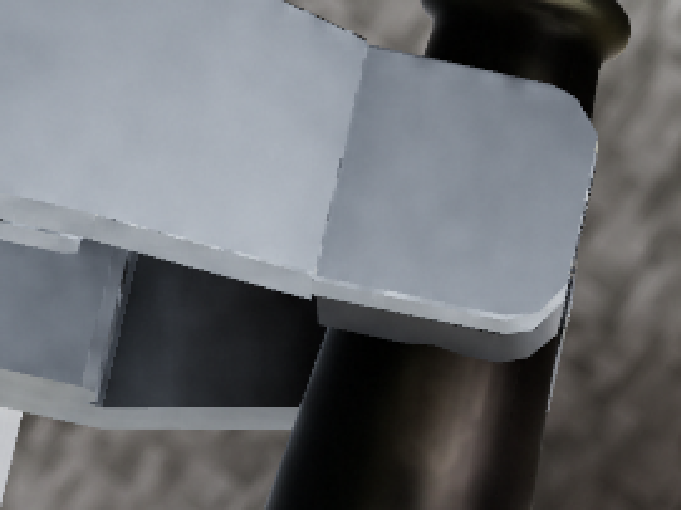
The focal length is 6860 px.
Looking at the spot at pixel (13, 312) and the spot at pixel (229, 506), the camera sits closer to the spot at pixel (13, 312).
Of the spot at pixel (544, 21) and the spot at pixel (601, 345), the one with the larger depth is the spot at pixel (601, 345).
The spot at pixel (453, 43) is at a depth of 0.518 meters.
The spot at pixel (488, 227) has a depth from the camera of 0.494 meters.
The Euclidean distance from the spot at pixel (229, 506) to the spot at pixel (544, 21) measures 0.913 meters.
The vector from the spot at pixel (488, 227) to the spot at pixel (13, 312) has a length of 0.058 meters.
